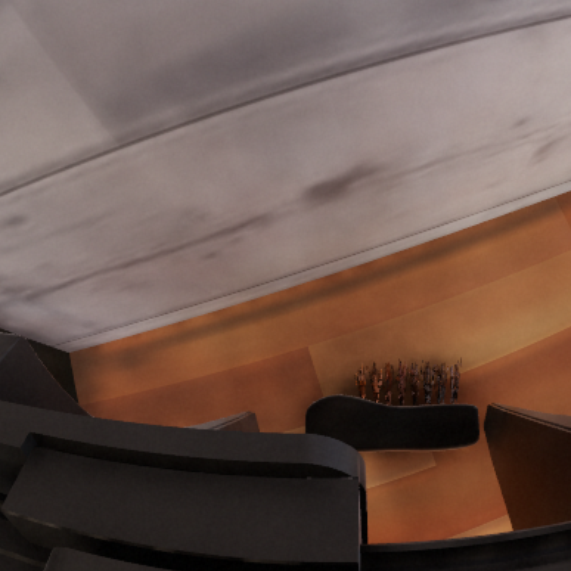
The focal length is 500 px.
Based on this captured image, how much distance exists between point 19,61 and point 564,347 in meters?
0.202

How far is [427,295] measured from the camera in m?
0.197

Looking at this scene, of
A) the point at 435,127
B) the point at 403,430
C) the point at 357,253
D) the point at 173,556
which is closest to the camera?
the point at 173,556

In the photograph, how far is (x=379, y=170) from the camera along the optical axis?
0.430 feet

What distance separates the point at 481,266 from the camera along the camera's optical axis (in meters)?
0.196

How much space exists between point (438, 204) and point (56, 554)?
16.0cm

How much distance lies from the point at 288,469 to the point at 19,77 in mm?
70

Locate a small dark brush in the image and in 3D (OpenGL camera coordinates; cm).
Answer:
(464, 425), at (5.9, -5.0, -15.9)

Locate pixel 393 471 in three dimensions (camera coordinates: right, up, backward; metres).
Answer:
(0.039, -0.073, -0.182)

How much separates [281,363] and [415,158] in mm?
104

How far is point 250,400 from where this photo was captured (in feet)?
0.652

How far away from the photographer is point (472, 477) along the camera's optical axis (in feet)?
0.576

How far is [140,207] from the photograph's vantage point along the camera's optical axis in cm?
11.7

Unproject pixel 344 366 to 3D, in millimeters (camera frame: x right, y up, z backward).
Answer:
(23, -32, -196)

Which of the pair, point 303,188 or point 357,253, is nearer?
point 303,188

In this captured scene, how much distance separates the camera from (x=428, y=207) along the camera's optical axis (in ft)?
0.547

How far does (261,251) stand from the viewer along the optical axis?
163 millimetres

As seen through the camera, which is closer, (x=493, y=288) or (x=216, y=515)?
(x=216, y=515)
